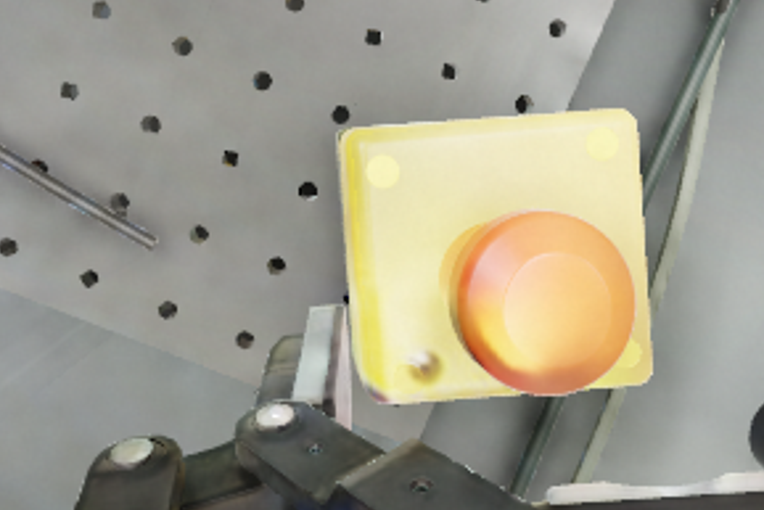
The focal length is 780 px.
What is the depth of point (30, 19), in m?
0.230
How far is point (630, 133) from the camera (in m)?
0.194
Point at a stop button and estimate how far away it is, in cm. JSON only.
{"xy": [530, 215], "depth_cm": 16.1}
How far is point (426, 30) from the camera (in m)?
0.239
